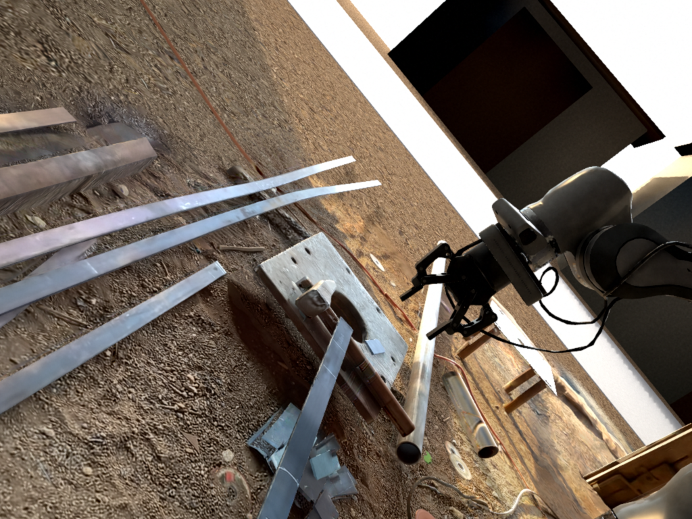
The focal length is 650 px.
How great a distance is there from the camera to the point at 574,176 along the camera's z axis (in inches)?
37.30

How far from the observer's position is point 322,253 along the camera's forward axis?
1.26 m

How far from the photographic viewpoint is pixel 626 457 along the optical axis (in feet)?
7.32

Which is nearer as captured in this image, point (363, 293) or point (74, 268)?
point (74, 268)

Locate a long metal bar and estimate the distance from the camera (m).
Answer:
(8,257), 0.667 m

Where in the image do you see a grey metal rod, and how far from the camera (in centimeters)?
[292,461], 71.8 centimeters

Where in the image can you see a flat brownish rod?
(60, 117)

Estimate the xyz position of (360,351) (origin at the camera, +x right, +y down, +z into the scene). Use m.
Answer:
(0.023, 0.147, 1.041)

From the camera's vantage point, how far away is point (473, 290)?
0.95 meters

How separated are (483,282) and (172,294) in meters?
0.45

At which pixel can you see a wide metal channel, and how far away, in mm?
(38,185), 775 mm

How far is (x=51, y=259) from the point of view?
0.75 metres

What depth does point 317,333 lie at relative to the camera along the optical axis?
101.3 centimetres

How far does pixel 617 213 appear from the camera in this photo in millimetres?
934

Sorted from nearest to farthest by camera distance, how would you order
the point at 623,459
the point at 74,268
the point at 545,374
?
the point at 74,268, the point at 545,374, the point at 623,459

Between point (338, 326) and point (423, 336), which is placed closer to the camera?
point (338, 326)

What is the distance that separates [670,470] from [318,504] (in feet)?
5.88

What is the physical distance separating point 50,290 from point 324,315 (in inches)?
17.67

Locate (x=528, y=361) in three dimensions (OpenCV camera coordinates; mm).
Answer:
(539, 300, 1911)

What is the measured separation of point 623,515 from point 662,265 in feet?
1.88

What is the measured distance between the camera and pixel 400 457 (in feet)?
3.65
